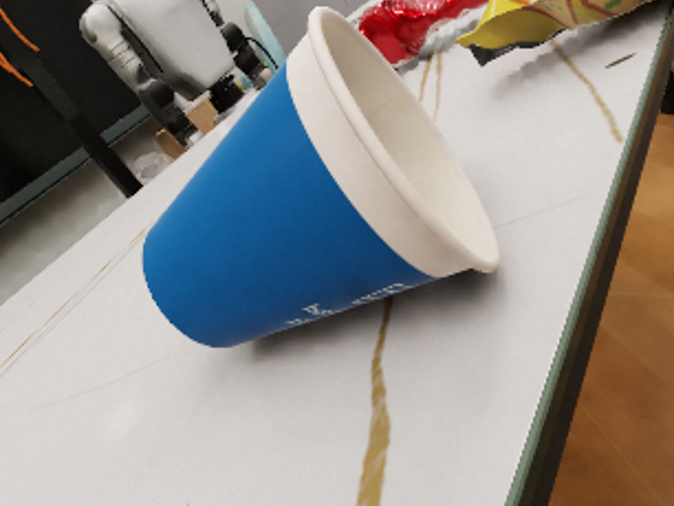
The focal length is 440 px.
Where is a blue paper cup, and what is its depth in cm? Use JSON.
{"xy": [265, 240], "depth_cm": 11.5}
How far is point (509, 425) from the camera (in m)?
0.091
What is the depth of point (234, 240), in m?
0.121
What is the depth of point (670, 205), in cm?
105.5
